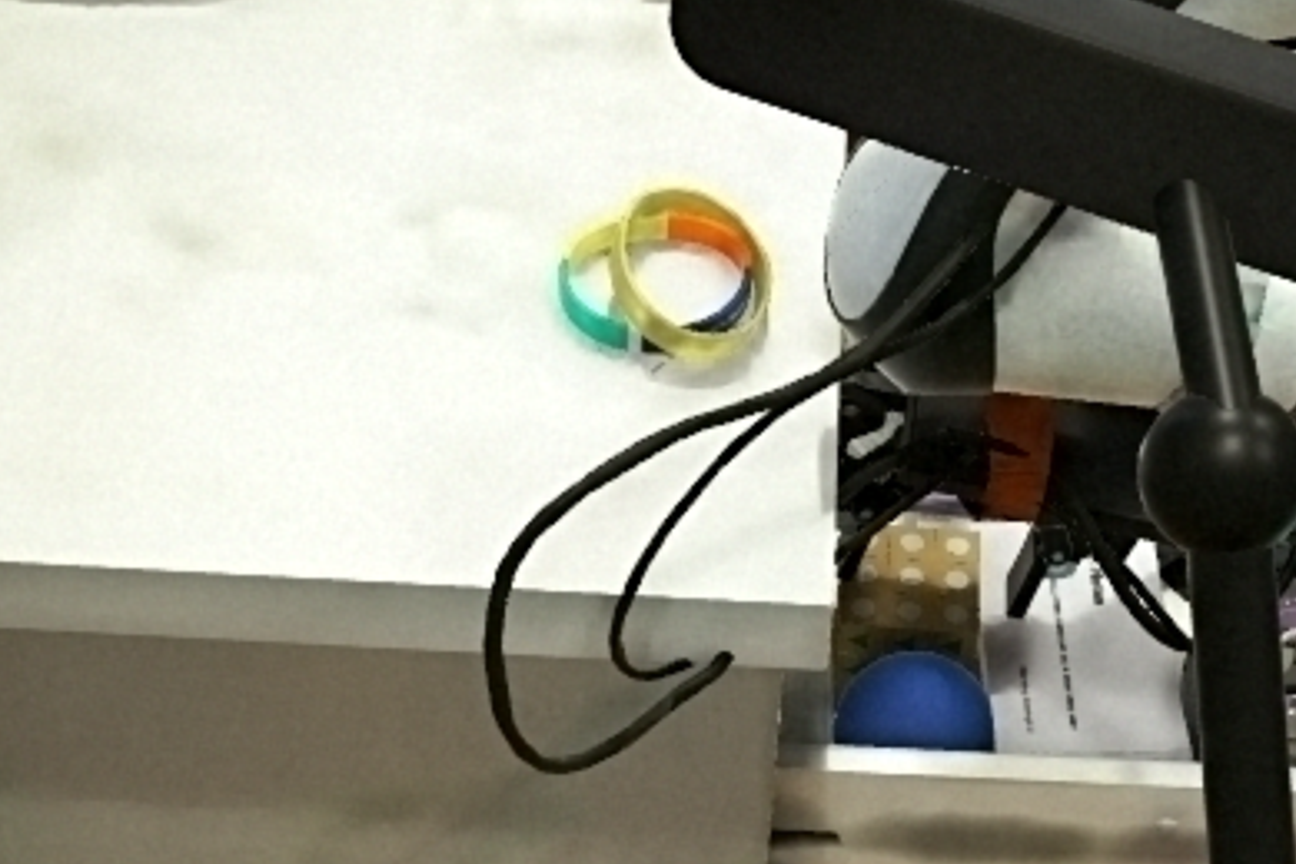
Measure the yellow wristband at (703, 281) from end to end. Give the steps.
Real size ≈ 5.9 cm
Edges: (615, 237), (765, 312)
Size in the image = √((765 - 615)² + (312 - 237)²) = 168 px
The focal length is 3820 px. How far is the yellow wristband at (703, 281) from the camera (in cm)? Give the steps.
Distance from the camera = focal length · real size / size in the image = 3820 · 5.9 / 168 = 134.2 cm
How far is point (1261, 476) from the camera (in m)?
0.59
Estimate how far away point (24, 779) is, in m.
1.43
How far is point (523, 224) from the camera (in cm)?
138.5
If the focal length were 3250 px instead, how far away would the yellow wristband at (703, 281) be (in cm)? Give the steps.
Distance from the camera = focal length · real size / size in the image = 3250 · 5.9 / 168 = 114.1 cm
